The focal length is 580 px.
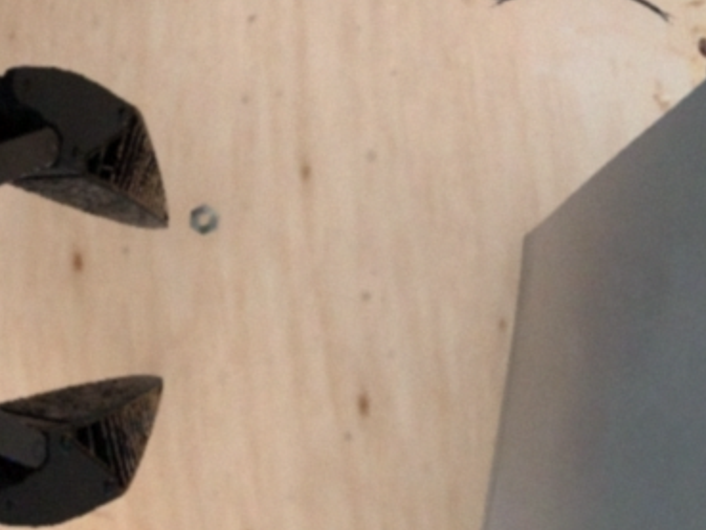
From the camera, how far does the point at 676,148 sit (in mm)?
90

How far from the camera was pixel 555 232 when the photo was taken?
0.579 ft

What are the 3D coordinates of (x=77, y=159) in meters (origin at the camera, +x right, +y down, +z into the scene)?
(-0.064, -0.024, 0.123)

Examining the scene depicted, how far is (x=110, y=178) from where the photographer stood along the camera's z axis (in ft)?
0.461

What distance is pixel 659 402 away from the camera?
0.284 ft

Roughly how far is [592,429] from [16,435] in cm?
12.0

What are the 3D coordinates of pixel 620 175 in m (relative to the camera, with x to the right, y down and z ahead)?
(0.059, -0.019, 0.117)

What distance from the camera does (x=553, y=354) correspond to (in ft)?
0.516

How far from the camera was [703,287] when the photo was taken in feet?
0.255

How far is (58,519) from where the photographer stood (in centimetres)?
11.3

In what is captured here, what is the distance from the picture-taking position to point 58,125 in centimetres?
11.5

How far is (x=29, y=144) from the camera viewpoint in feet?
0.348

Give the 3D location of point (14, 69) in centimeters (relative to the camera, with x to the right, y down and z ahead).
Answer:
(-6.9, -3.8, 9.9)
